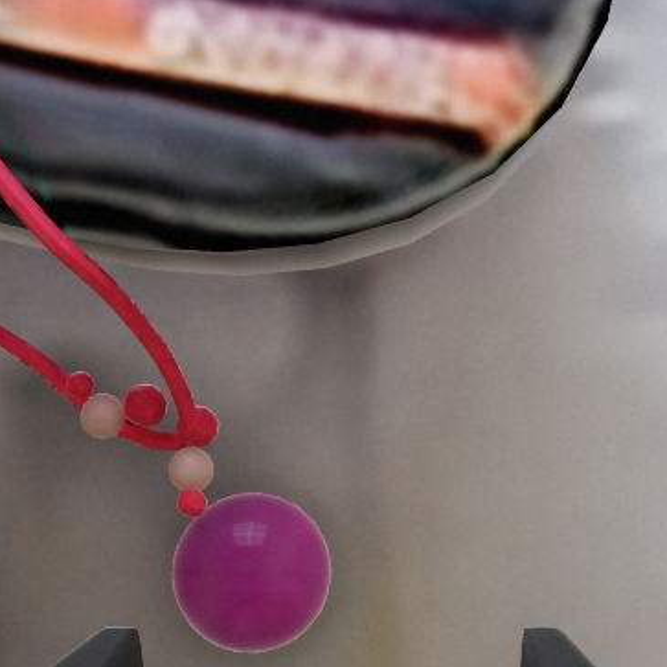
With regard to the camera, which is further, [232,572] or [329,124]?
[232,572]

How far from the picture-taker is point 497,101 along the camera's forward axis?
0.423 feet

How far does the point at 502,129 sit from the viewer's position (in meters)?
0.128

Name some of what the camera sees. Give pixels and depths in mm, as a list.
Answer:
- red cord [192, 471]: 140 mm
- purple ball [239, 594]: 155 mm

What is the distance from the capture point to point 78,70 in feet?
0.416

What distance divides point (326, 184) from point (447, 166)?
12 millimetres

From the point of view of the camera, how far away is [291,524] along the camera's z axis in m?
0.159

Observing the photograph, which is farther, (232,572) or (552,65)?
(232,572)

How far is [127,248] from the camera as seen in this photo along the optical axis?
0.416ft

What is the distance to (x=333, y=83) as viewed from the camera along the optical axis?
128 millimetres

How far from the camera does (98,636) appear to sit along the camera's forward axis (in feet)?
0.333

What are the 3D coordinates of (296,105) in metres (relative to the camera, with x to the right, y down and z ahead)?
(-0.004, -0.022, 0.128)

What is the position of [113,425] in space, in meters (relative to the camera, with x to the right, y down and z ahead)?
(-0.024, 0.010, 0.143)

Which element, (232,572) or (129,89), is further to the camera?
(232,572)

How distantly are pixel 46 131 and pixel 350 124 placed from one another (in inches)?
1.15

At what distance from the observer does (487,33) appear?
13.0cm
